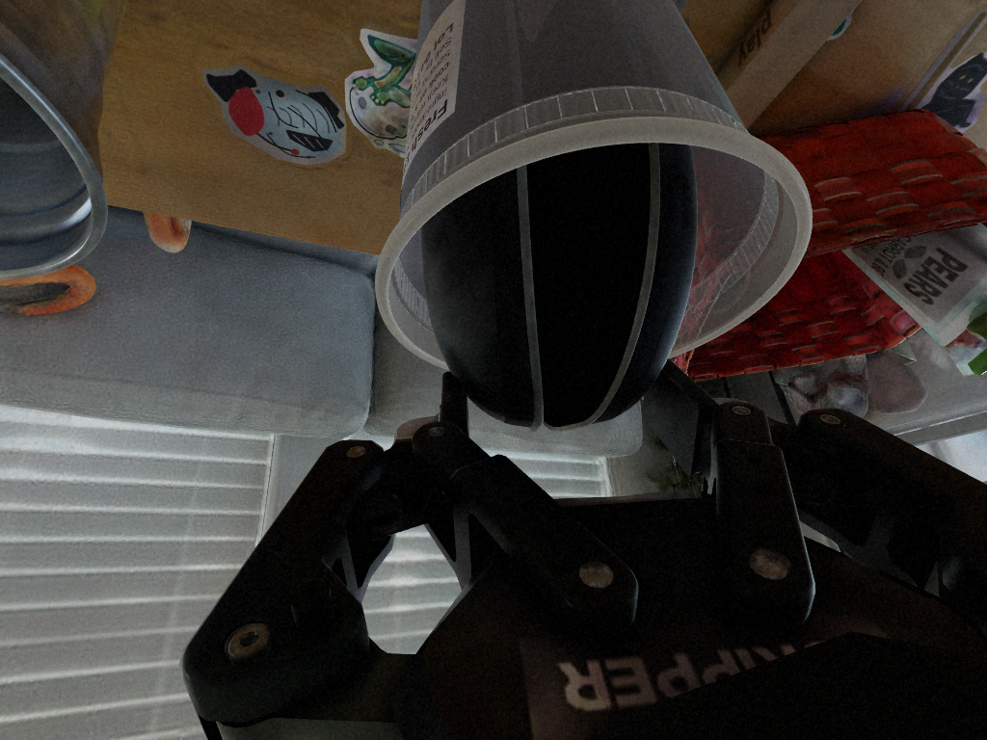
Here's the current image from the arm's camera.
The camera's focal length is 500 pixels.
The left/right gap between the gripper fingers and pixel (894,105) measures twenty centimetres right.
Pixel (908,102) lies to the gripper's right.
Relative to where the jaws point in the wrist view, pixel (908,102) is ten centimetres up.
